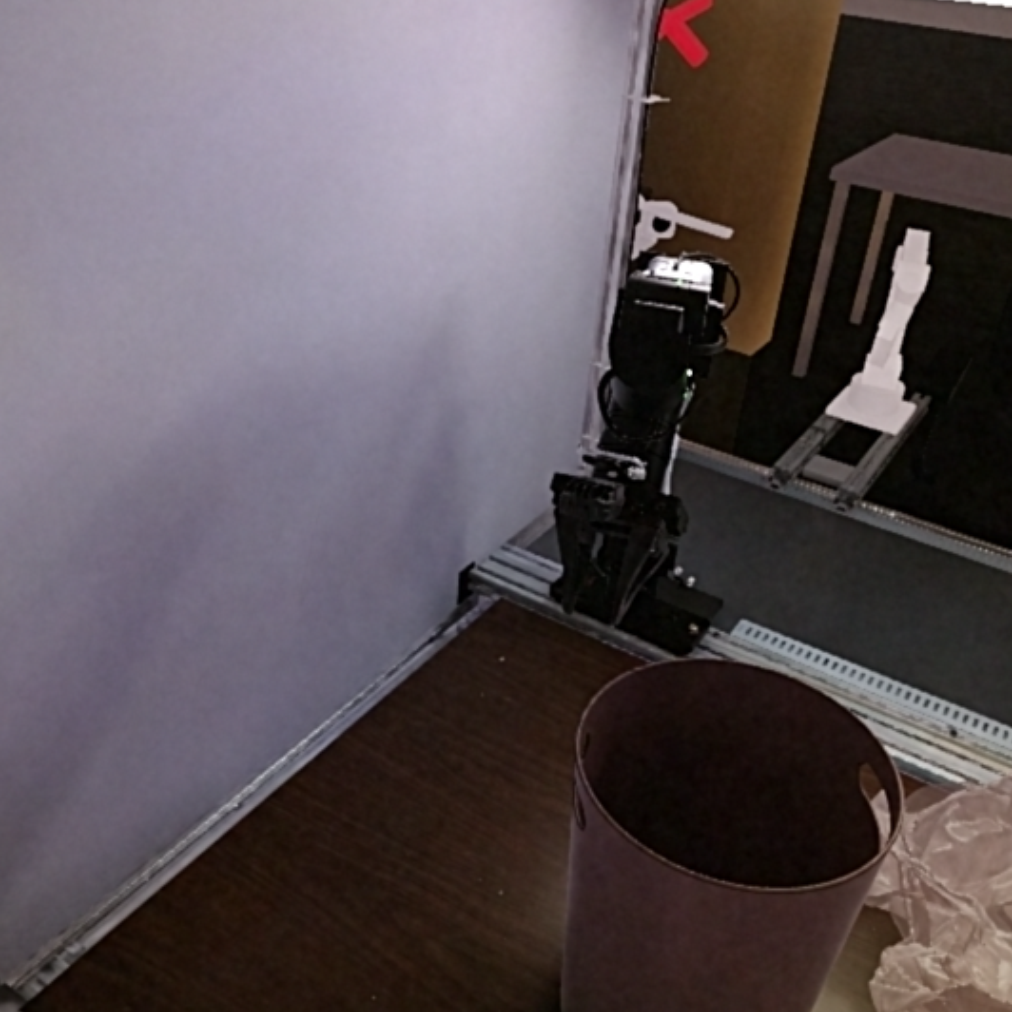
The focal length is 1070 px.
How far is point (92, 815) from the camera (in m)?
0.952
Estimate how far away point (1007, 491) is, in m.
2.311
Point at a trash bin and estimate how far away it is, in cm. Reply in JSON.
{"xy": [754, 855], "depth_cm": 90.6}
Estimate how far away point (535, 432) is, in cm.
145.0
